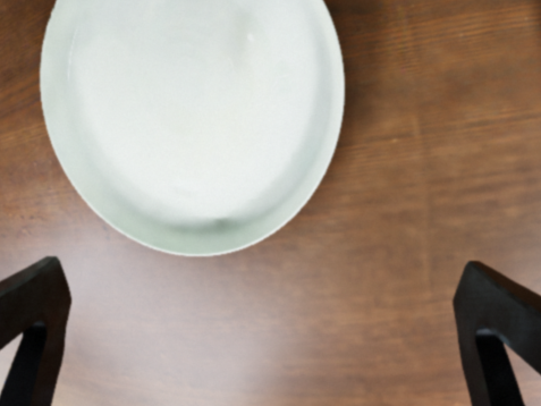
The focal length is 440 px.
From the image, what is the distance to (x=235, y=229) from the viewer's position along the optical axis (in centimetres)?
24.3

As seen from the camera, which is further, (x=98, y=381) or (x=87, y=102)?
(x=98, y=381)

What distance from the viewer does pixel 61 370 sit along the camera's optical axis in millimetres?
370

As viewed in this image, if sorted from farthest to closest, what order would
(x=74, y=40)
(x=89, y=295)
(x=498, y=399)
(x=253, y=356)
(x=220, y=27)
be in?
(x=89, y=295) > (x=253, y=356) > (x=74, y=40) > (x=220, y=27) > (x=498, y=399)

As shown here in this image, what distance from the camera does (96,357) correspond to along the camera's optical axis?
342 mm

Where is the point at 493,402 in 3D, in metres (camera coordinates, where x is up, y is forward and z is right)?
(-0.043, 0.078, 0.047)

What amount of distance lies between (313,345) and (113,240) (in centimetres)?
14.9

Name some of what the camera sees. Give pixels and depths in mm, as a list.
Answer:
- white plate (191, 23): 217 mm

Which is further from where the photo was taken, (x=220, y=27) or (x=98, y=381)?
(x=98, y=381)

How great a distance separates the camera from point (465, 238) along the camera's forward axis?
0.702ft

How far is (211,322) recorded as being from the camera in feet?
0.932

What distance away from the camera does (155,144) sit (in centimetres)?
24.8

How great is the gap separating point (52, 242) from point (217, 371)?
0.158 m

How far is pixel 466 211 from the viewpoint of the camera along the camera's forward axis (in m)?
0.209

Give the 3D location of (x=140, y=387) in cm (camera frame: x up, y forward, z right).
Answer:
(-15.6, 33.5, -10.7)

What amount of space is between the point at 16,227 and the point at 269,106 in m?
0.245

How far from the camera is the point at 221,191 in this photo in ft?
0.800

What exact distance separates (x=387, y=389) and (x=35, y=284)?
24.0 centimetres
